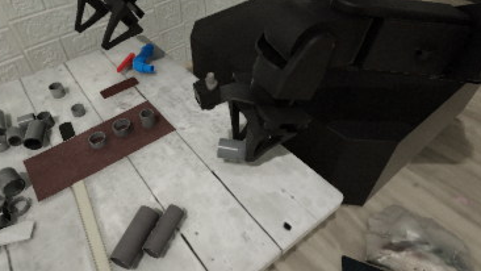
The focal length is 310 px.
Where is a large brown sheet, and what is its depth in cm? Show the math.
Pixel: (55, 176)
Edges: (30, 181), (162, 115)
Apparent span = √((162 - 30)² + (181 - 115)²) = 148 px
Physical span ≈ 22.8 cm
Depth = focal length × physical span / apparent span = 310 × 22.8 / 148 = 47.8 cm
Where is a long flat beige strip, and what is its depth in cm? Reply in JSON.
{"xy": [100, 247], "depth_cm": 38.7}
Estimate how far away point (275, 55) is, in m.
0.36
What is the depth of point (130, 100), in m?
0.59
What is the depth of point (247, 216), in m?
0.41
